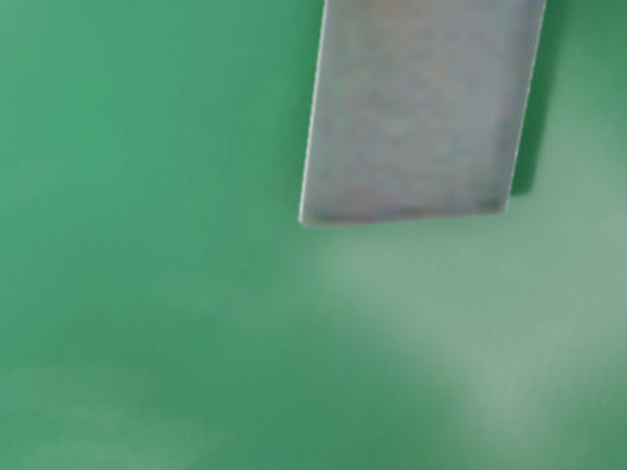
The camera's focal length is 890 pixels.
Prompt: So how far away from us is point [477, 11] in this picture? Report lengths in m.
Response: 0.134 m.

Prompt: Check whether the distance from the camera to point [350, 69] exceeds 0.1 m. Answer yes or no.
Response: Yes.

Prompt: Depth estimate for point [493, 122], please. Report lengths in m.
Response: 0.145 m.

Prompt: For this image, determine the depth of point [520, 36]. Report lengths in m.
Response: 0.136 m.

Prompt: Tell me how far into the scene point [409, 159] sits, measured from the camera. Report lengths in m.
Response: 0.150 m.

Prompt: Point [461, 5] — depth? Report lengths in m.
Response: 0.134 m.

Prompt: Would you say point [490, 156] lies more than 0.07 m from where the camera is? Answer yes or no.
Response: Yes.

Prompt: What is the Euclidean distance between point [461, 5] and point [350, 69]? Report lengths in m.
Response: 0.020 m.

